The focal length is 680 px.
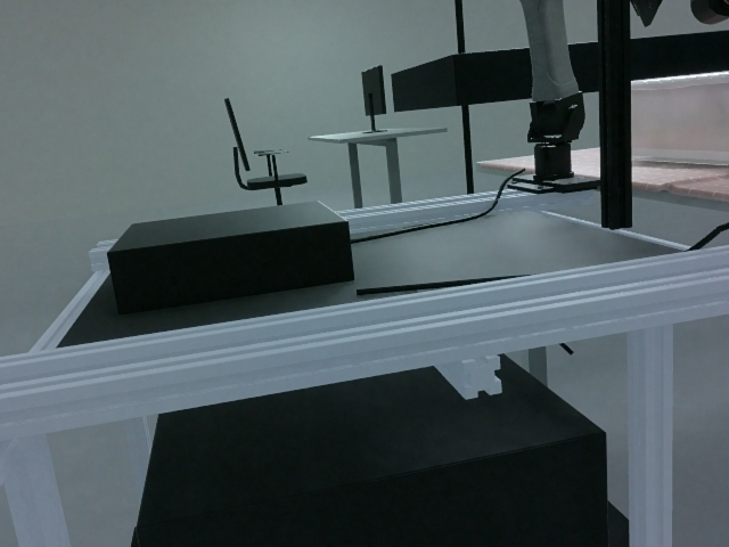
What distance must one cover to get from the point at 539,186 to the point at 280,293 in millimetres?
577

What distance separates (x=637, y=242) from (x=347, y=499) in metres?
0.458

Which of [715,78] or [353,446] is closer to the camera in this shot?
[353,446]

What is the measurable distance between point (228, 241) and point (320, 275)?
0.355 ft

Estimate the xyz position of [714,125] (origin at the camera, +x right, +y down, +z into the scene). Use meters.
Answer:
(0.586, -0.247, 1.140)

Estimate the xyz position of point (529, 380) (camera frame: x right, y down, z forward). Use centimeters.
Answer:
(21.8, 14.1, 90.2)

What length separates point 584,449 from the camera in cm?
74.2

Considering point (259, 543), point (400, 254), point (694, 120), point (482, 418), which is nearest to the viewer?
point (259, 543)

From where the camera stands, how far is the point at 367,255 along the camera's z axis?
905mm

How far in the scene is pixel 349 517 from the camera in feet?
2.290

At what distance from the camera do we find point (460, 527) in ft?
2.390

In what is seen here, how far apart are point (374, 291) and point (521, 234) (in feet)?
1.070

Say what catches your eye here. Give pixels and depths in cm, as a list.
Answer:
- black box (237, 259): 74.0 cm

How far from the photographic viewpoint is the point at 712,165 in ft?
3.790

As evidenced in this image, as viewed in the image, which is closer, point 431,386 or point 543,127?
point 431,386

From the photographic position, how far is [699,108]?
3.809 feet

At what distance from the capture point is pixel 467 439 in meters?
0.759

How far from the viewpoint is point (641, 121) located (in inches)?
51.77
